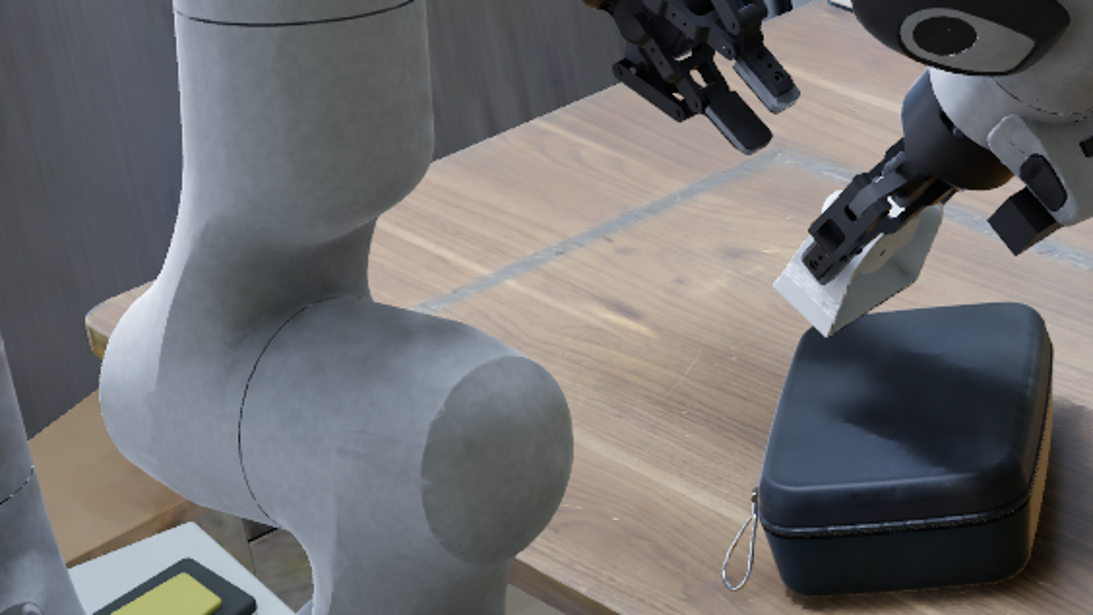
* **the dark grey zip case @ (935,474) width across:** 0.16m.
